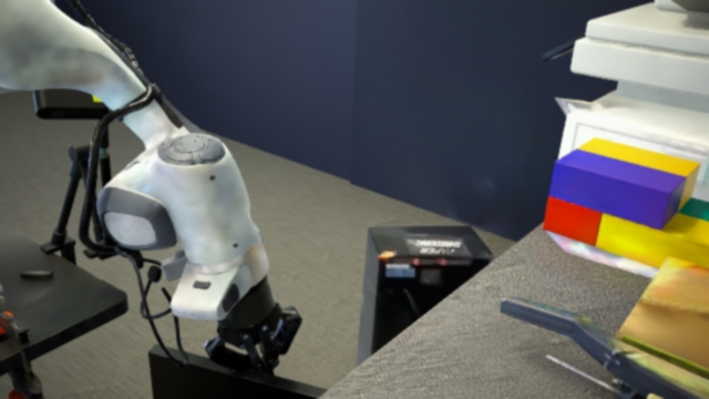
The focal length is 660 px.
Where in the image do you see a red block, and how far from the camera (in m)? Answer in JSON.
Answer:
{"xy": [557, 216], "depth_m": 1.158}

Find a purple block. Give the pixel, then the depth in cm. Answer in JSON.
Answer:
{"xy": [640, 197], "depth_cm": 105.5}

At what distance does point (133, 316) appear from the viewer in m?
2.364

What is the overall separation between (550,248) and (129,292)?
6.057ft

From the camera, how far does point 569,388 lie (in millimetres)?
796

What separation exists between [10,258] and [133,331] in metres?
1.192

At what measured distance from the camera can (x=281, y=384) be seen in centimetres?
84.0

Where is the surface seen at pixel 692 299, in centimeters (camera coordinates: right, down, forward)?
(45.9, 13.6, 89.2)

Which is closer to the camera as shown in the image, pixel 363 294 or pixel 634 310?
pixel 634 310

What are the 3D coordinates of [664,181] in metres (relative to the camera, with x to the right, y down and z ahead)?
(0.502, -0.030, 1.067)

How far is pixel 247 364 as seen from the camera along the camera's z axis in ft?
2.780

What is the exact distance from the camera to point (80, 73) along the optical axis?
74.3cm

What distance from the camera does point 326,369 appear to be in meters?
2.140

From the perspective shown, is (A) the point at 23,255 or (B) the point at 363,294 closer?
(A) the point at 23,255

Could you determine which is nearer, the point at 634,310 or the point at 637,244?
the point at 634,310

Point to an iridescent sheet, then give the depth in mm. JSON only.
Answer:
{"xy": [567, 244], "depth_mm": 1136}

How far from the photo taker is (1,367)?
91.1 cm

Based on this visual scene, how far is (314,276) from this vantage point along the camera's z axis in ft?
8.744

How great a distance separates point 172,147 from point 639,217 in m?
0.754

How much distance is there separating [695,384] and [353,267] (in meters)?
2.075

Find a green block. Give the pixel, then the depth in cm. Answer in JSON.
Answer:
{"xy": [696, 211], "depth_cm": 112.6}
